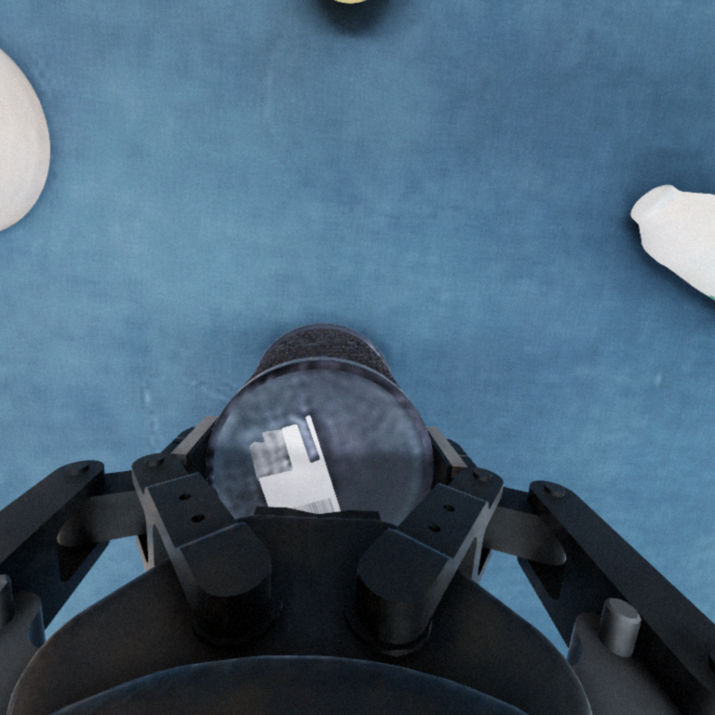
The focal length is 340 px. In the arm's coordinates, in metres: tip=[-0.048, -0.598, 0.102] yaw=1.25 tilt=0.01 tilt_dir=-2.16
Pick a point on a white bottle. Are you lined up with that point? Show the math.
White bottle: pixel (697, 253)
Where the gripper would land: (325, 386)
Offset right in the image ~ 0.203 m
Offset up in the image ~ 0.096 m
Image right, in the arm's axes = (cos(yaw), sin(yaw)) = (cos(1.25), sin(1.25)) = (0.315, 0.949)
Image up, in the arm's axes = (-sin(yaw), cos(yaw)) = (-0.949, 0.315)
Move = offset right * image right + offset up * image up = 0.203 * (0.315, 0.949) + 0.096 * (-0.949, 0.315) = (-0.027, 0.223) m
New position = tip + move = (-0.048, -0.598) + (-0.027, 0.223) = (-0.075, -0.375) m
Distance to move = sqrt((-0.027)**2 + 0.223**2) = 0.225 m
Lined up (within 0.02 m)? 0.225 >= 0.02, so no
